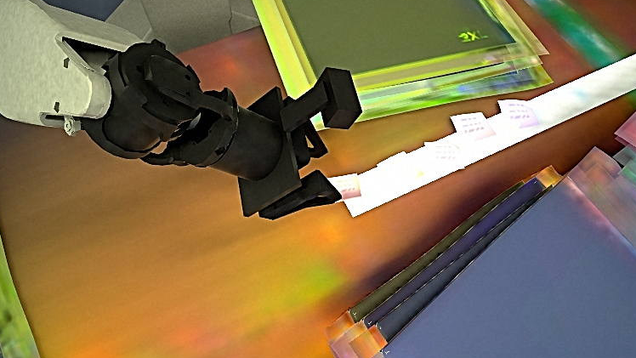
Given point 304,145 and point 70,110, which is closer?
point 70,110

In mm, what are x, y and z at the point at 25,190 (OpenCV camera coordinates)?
(-350, 13, 592)

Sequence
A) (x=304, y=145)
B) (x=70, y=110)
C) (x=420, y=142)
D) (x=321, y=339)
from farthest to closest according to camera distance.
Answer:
(x=420, y=142)
(x=321, y=339)
(x=304, y=145)
(x=70, y=110)

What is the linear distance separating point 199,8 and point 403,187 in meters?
0.74

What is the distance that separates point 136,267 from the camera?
0.54 meters

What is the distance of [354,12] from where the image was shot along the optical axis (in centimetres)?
64.4

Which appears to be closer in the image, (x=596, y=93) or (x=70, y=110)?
(x=70, y=110)

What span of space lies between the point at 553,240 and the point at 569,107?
245mm

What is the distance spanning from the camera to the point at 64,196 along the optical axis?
23.12 inches

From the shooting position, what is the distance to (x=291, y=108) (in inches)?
15.95

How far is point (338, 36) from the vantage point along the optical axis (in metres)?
0.62

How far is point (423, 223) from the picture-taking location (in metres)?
0.56

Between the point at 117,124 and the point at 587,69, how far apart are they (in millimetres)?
616

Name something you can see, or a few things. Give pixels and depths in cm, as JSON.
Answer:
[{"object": "white label", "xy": [447, 156], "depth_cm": 60.1}]

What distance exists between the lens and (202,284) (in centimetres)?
53.4

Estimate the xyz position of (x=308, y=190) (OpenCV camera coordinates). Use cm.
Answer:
(-0.9, 1.0, 43.1)

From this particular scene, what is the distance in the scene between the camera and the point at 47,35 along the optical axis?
1.105ft

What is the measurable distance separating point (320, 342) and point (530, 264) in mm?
219
